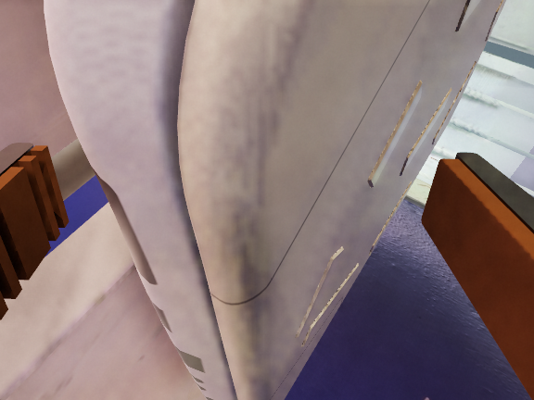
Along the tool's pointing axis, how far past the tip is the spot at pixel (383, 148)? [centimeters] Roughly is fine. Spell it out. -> three centimetres
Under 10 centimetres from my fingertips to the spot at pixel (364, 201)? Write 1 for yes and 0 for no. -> 1
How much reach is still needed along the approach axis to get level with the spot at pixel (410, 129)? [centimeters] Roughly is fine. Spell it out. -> five centimetres
